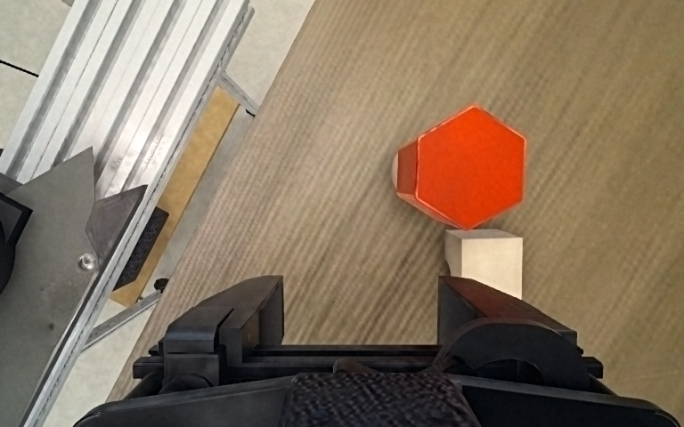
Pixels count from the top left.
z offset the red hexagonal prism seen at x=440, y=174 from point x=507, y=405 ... 0.070 meters
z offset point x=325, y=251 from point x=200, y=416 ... 0.144 meters
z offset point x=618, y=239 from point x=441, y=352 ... 0.136 meters
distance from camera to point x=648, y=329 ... 0.211 meters
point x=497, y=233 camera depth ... 0.190 meters
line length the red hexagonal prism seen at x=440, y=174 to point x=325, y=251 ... 0.093 meters
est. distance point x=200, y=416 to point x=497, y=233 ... 0.167 meters
